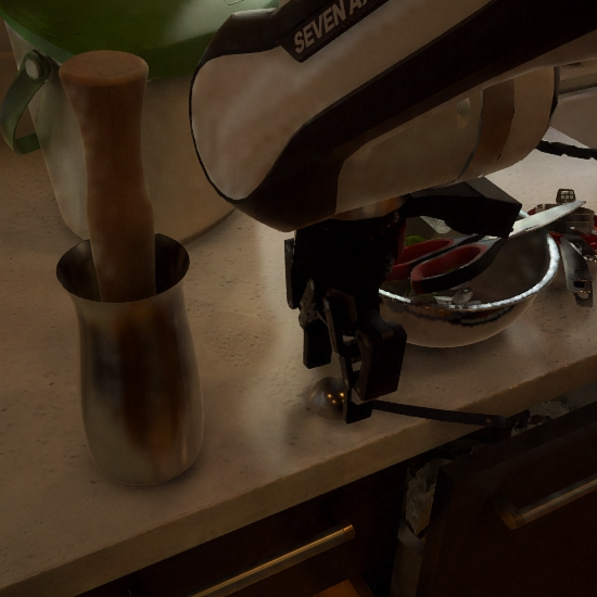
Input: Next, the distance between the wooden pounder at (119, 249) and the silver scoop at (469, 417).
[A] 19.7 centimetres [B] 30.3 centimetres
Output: B
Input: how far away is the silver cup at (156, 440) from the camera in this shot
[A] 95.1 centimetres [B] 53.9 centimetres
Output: B
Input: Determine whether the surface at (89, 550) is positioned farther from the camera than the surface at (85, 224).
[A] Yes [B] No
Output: B
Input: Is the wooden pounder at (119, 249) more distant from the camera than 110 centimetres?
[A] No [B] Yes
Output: A
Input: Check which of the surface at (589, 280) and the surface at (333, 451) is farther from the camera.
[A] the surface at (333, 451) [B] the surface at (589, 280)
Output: B
